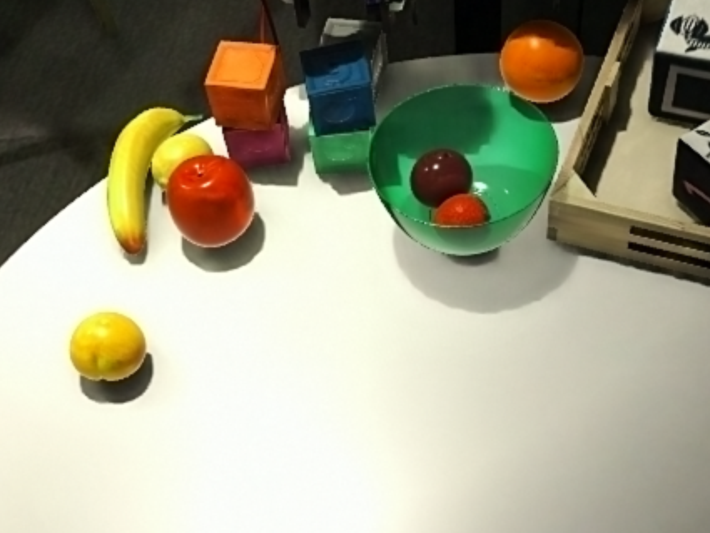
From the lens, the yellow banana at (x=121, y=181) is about 103.9 cm away.
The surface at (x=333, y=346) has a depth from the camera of 96.0 cm.
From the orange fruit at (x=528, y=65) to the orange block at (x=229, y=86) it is 26.3 cm.
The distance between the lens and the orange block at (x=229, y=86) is 99.9 cm.
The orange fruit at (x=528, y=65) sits 104.7 cm from the camera.
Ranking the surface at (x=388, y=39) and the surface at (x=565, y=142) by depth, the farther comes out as the surface at (x=388, y=39).
